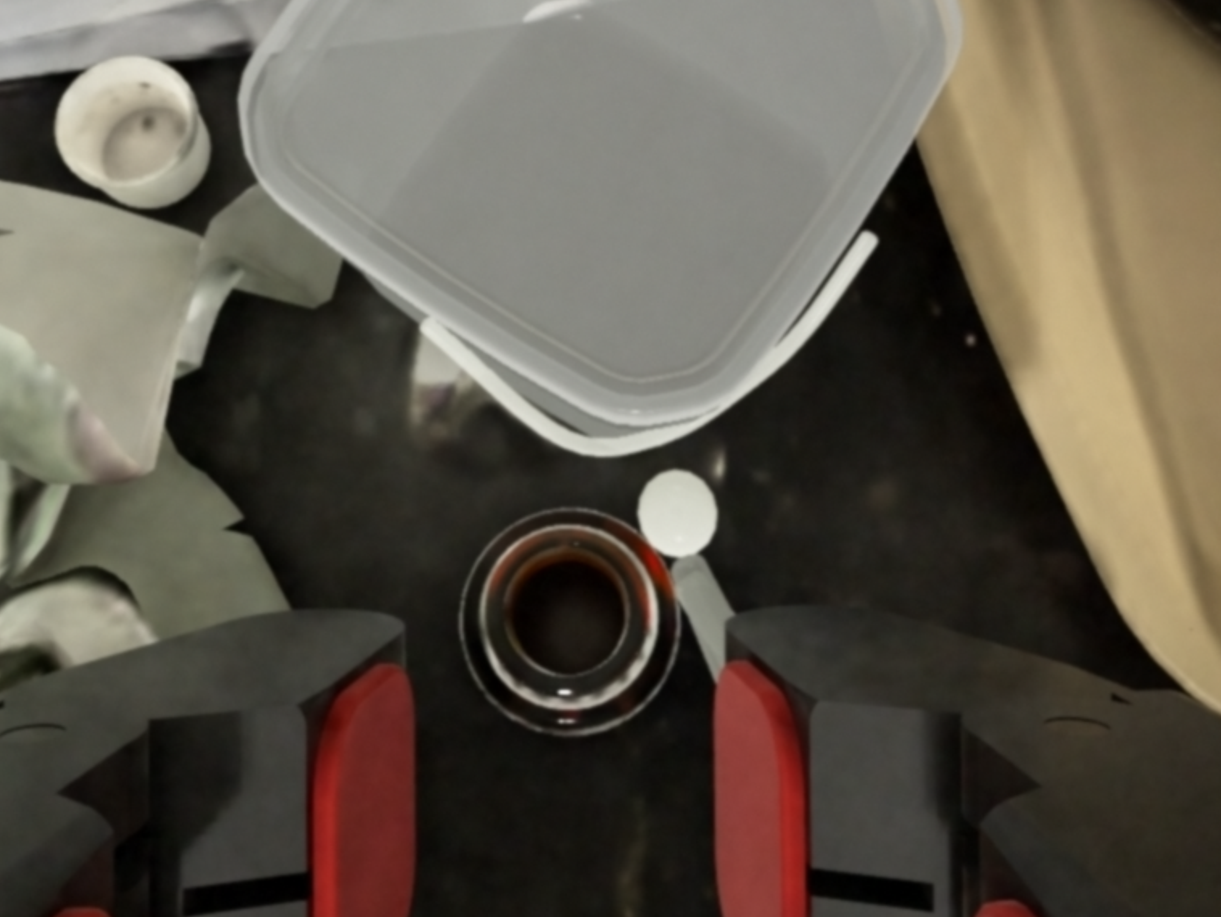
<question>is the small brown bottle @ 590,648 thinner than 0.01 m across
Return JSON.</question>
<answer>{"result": false}</answer>
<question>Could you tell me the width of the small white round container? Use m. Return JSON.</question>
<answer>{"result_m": 0.028}</answer>
